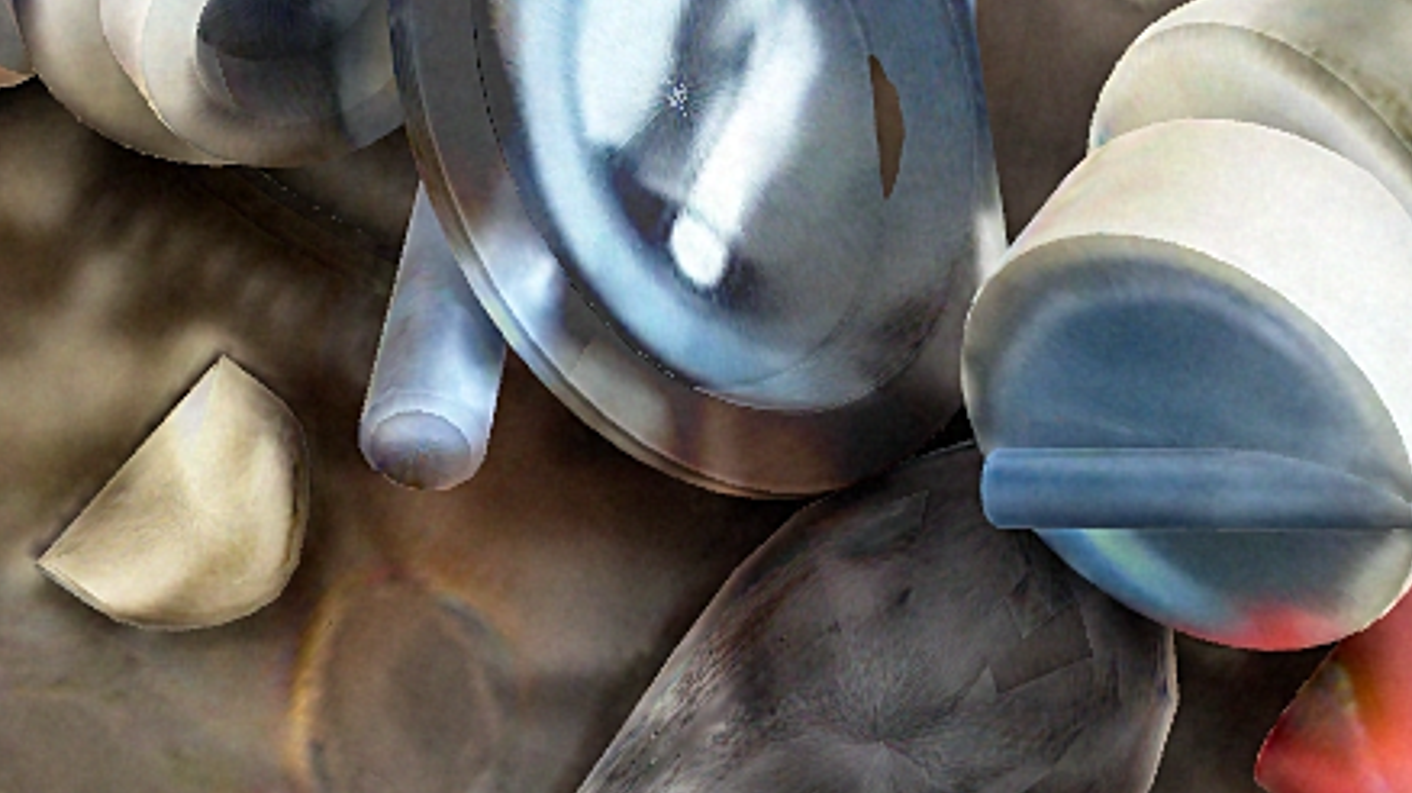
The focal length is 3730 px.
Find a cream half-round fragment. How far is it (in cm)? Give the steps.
Pixel: (195, 504)
Edges: (119, 622), (297, 422)
Size in the image = √((297 - 119)² + (622 - 422)²) = 268 px
Physical size ≈ 3.9 cm
Distance from the camera = focal length × physical size / size in the image = 3730 × 3.9 / 268 = 54.3 cm
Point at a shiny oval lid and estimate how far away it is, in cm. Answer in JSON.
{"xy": [588, 98], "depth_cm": 51.0}
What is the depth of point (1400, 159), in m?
0.457
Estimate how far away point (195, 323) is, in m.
0.549
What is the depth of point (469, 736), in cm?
50.5
